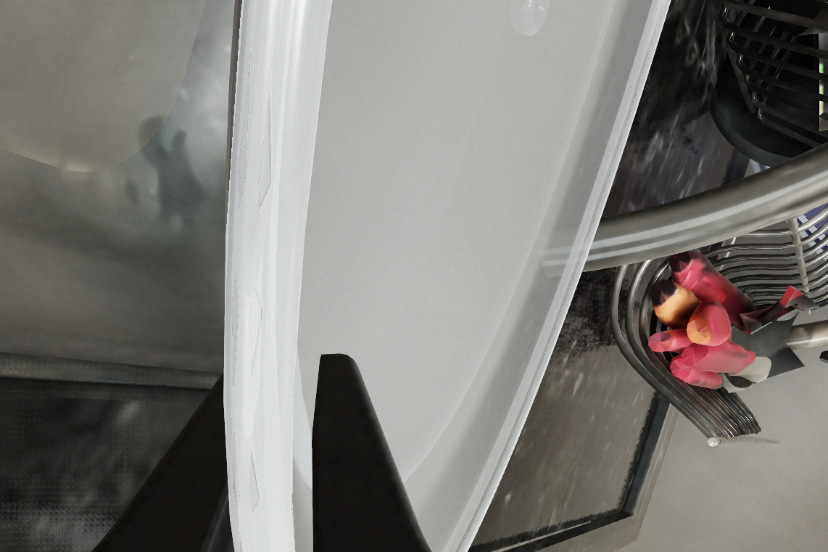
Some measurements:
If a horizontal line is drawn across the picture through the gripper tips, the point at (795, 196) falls above it.
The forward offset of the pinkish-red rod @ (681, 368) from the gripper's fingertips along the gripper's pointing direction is 22.4 centimeters.
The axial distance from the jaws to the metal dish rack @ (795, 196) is 17.2 centimeters.
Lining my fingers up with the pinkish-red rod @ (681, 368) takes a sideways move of 14.7 centimeters to the right.
